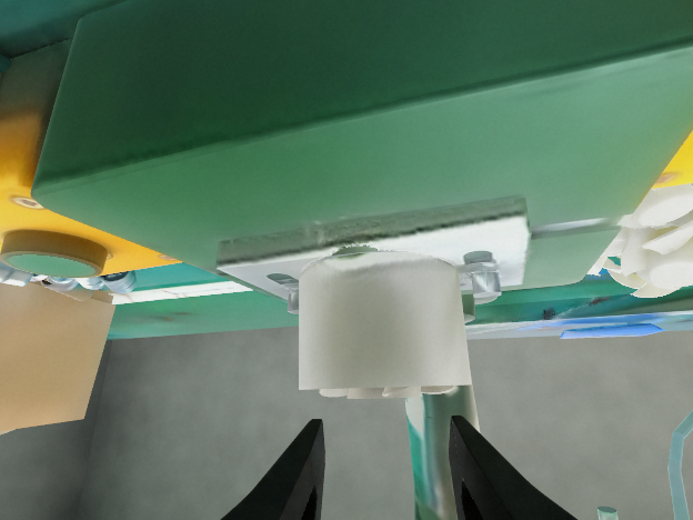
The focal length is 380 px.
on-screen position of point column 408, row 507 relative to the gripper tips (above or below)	below
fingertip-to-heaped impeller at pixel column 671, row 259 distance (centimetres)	16.2
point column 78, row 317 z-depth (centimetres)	38.8
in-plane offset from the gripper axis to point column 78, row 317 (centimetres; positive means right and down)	-30.4, 11.1
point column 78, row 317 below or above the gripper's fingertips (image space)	above
